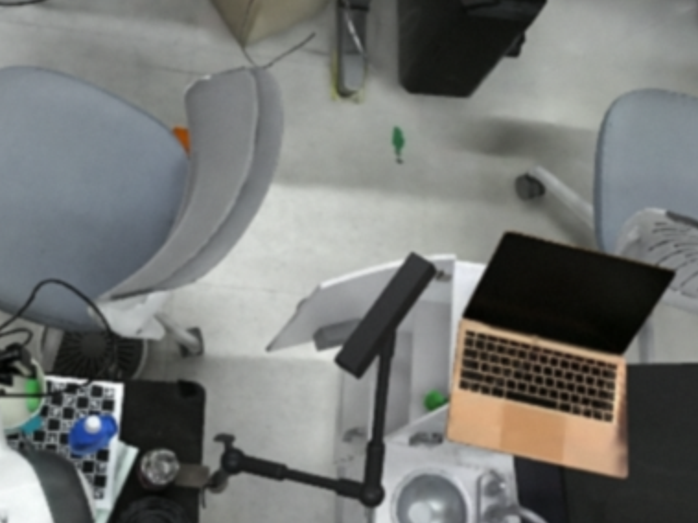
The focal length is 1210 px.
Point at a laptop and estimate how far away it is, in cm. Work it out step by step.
Location: (544, 332)
Endpoints: (529, 458), (579, 247)
Apparent size = sqrt((579 - 529)^2 + (458 - 247)^2) = 217 px
Physical size ≈ 36.6 cm
Depth = focal length * physical size / apparent size = 1210 * 36.6 / 217 = 204.1 cm
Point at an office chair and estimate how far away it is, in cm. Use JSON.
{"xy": [663, 205], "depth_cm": 267.3}
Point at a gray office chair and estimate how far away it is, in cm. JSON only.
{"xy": [116, 209], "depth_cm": 233.8}
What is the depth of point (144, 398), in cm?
199.9
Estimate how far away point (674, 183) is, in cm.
269.5
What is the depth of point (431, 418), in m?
2.138
